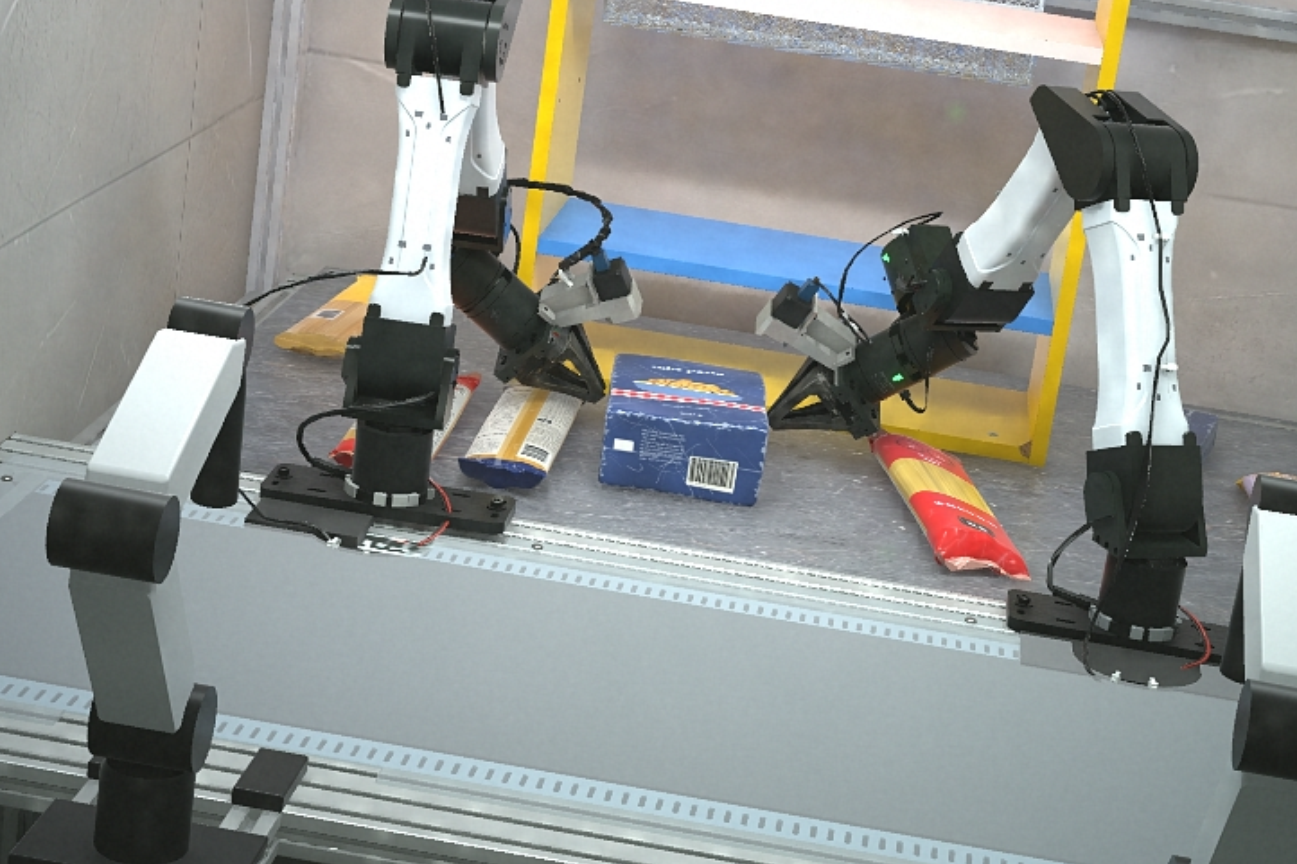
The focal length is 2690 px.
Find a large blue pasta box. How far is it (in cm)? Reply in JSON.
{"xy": [694, 423], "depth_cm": 231.1}
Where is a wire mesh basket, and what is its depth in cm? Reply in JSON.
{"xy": [649, 20], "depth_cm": 278.8}
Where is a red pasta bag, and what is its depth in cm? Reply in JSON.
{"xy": [956, 514], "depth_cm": 229.2}
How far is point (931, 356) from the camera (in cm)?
238.7
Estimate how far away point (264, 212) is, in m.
2.928
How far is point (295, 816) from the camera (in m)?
1.627
